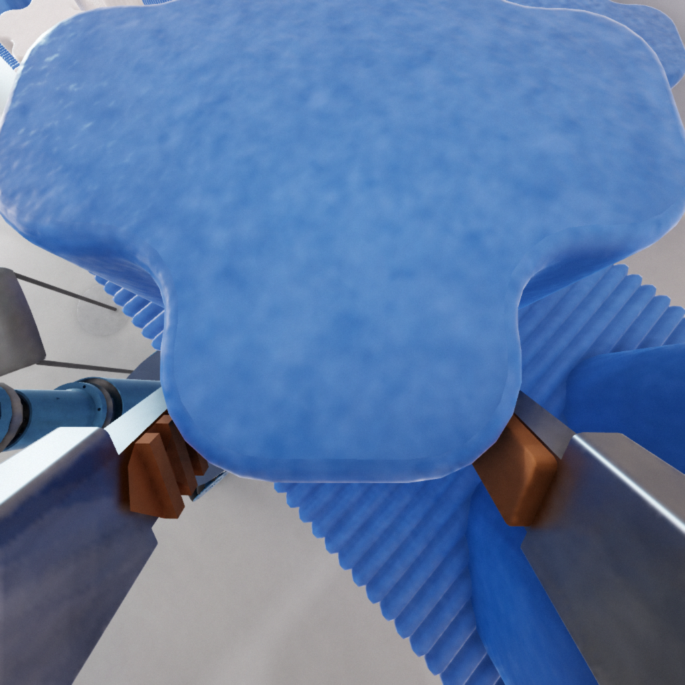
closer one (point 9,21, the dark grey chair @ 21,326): point 9,21
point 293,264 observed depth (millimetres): 41
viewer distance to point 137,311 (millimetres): 93
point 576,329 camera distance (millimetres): 91
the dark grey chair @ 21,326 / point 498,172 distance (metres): 1.322
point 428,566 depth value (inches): 3.0
